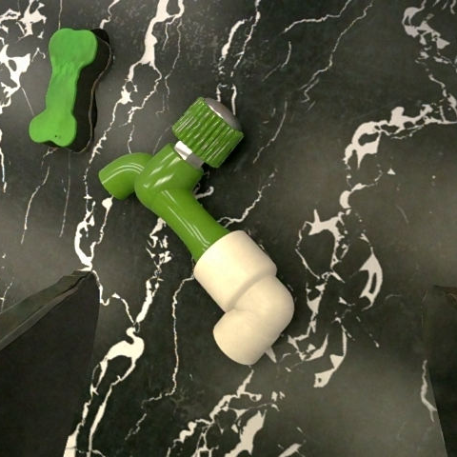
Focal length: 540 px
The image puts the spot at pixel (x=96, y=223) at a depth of 347 mm.
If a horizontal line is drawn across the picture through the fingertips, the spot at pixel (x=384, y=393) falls below it.
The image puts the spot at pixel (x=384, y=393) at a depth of 288 mm.
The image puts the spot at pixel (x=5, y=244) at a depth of 365 mm.
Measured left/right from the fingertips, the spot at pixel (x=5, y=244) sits 172 mm to the left.
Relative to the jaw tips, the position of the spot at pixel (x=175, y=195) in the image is higher.
